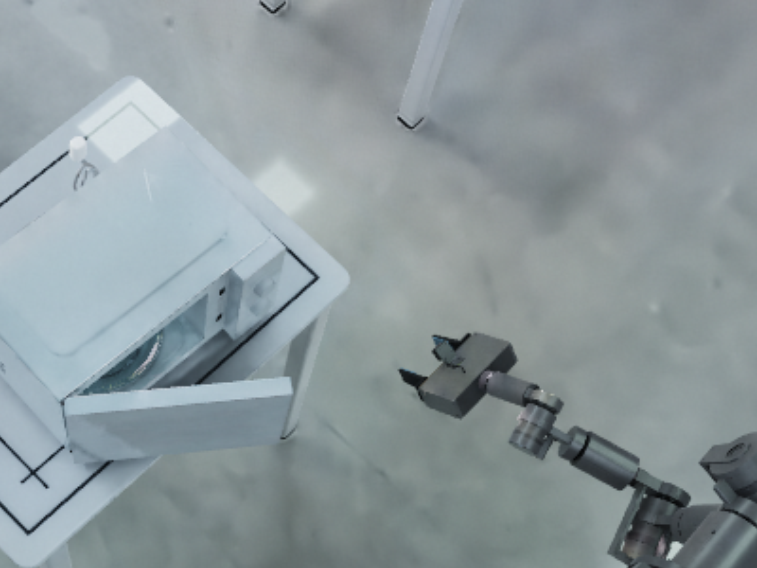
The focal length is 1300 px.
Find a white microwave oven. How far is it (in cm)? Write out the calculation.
Location: (173, 209)
Edges: (42, 214), (267, 444)
Apparent span = sqrt((267 - 42)^2 + (444 - 214)^2) = 322 px
Actual span ≈ 53.2 cm
Distance from the camera = focal length * actual span / apparent span = 1300 * 53.2 / 322 = 214.8 cm
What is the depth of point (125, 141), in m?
2.432
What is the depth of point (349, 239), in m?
3.280
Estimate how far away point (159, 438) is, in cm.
213.5
